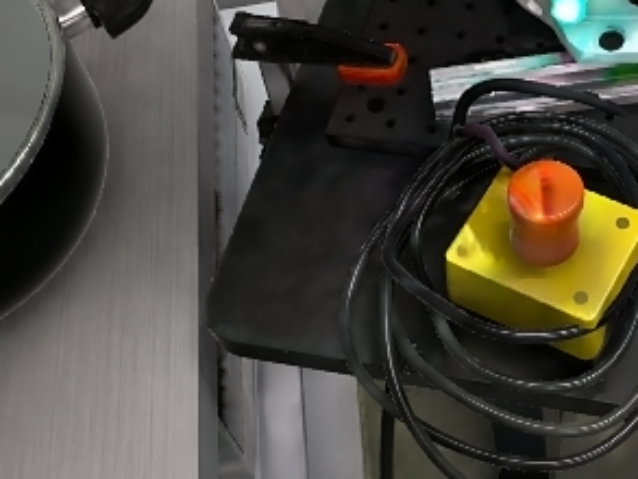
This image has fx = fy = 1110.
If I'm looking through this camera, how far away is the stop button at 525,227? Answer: It's about 50.8 centimeters away.
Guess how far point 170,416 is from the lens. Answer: The camera is 62.8 centimeters from point 170,416.
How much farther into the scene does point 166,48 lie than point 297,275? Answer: by 15.1 centimeters
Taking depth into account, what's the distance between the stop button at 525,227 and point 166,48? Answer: The distance is about 35.9 centimeters.
